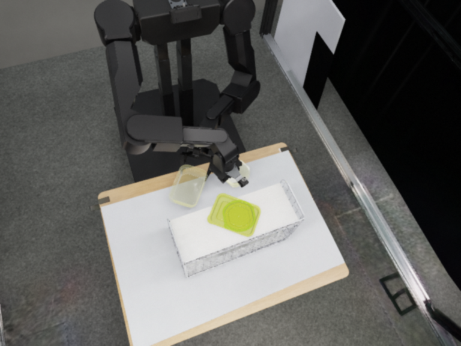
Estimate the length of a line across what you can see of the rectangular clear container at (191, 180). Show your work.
Real size ≈ 11.0 cm
Opposite edges: (174, 180), (202, 191)
Apparent size = √((202 − 174)² + (191 − 180)²) = 30 px
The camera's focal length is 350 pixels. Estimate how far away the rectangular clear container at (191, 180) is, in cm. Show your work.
Distance from the camera = focal length × real size / apparent size = 350 × 11.0 / 30 = 128.3 cm
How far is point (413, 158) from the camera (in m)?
1.733
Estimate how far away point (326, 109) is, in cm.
241.4
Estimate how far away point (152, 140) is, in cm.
101.9
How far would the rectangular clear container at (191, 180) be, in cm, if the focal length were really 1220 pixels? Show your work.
Distance from the camera = focal length × real size / apparent size = 1220 × 11.0 / 30 = 447.3 cm
